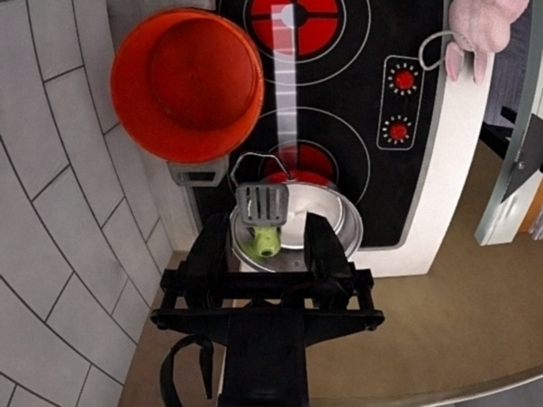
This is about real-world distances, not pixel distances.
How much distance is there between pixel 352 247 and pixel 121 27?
0.765ft

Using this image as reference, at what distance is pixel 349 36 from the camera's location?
0.461ft

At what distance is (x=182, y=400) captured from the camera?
0.151 meters

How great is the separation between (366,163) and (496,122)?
963 mm

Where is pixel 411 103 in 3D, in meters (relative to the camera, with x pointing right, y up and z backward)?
(0.093, 0.067, -0.162)

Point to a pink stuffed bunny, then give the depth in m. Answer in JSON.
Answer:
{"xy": [486, 20], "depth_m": 0.100}

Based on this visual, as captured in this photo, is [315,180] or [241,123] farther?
[315,180]

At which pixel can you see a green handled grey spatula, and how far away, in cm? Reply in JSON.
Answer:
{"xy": [266, 234], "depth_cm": 20.3}

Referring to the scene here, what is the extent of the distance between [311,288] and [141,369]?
15.7 cm

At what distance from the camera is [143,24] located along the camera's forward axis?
10.5cm

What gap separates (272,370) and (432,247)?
23.0 cm

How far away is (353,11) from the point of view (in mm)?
131

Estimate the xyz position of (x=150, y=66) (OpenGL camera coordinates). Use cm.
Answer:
(-7.8, 8.8, -15.3)

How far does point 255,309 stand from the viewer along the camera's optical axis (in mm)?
103

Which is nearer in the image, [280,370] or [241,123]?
[280,370]

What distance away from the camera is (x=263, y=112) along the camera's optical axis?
0.175 meters

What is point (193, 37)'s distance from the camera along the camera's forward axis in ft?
0.467

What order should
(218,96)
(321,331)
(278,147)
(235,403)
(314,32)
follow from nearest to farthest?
(235,403)
(321,331)
(314,32)
(218,96)
(278,147)

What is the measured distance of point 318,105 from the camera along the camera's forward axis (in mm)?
170

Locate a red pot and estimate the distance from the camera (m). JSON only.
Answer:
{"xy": [173, 87], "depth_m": 0.163}
